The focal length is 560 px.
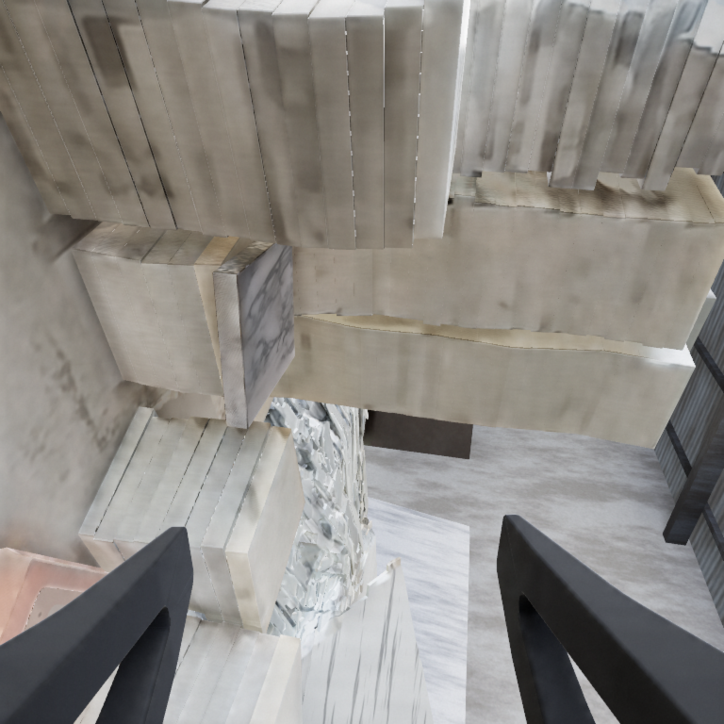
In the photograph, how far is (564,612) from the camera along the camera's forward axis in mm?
80

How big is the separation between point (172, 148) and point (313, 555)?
58.78 inches

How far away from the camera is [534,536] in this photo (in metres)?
0.10

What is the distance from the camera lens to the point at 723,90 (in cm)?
30.8

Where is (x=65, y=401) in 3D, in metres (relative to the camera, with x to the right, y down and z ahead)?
(-0.173, 0.023, 0.326)

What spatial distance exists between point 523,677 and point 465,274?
13.59 inches

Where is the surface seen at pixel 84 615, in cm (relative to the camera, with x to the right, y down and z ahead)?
(-3.7, 3.4, 7.6)

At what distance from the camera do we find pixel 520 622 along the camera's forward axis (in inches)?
3.87

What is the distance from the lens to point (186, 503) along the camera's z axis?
0.36 metres

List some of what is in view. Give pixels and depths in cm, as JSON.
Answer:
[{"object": "veined marble tile", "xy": [244, 336], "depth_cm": 31.9}]

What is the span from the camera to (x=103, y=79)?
9.51 inches

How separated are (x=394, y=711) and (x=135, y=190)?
5.925ft

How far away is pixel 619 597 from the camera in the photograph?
0.08 m

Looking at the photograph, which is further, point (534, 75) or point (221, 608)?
point (221, 608)

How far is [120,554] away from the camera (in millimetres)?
358

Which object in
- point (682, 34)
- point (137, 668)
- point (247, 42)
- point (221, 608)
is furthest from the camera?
point (221, 608)

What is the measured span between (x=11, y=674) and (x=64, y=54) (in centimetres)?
25.2

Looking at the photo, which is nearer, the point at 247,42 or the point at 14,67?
the point at 247,42
